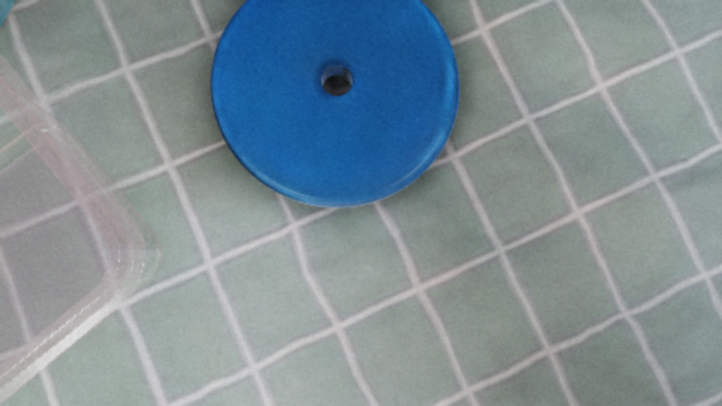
The photo places the blue round disc at (378, 113) at a depth of 18.6 cm.
The spot at pixel (257, 285) appears at a camera distance of 18.8 cm.
From the viewpoint of this photo, the spot at pixel (350, 7) is 19.0 cm away.
The distance from the camera to the spot at pixel (488, 327) is 18.8 cm.
The range from the camera to the spot at pixel (151, 299) is 18.6 cm.
The 3D distance between the blue round disc at (378, 113) and the spot at pixel (289, 128) comes to 3.8 cm.
The estimated distance from the spot at pixel (151, 299) to the spot at pixel (350, 7) is 15.3 cm.
